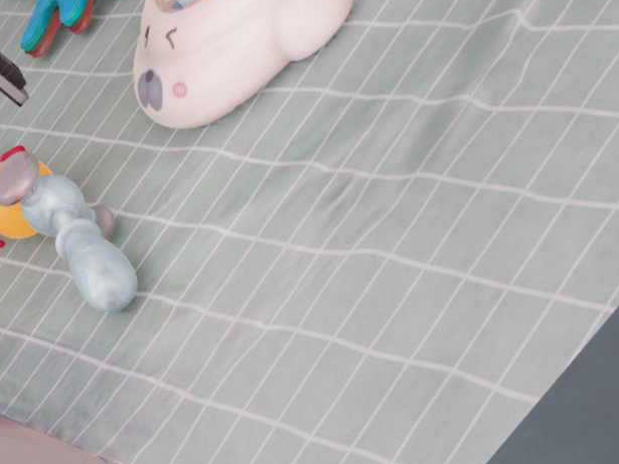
> Work out whether point (78, 10) or point (99, 298) is the more distant one.
point (78, 10)
> How far away does point (245, 22) sit from the point where this was shot (metres)? Number only.
1.6
> what is distance of point (228, 92) to the camera
Use metres. Number only.
1.6
